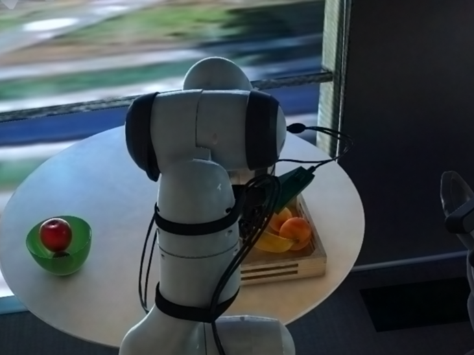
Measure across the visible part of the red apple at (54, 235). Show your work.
True span ≈ 7.4 cm
Opposite edges: (39, 235), (71, 235)
Apparent span = 71 - 39 = 32 px
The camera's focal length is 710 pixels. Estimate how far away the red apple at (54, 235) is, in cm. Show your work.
Depth = focal length · true span / apparent span = 710 · 7.4 / 32 = 164.2 cm
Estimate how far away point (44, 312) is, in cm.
158.6
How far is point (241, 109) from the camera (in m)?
0.918
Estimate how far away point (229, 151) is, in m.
0.928
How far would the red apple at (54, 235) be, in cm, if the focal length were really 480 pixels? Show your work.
Depth = focal length · true span / apparent span = 480 · 7.4 / 32 = 111.0 cm
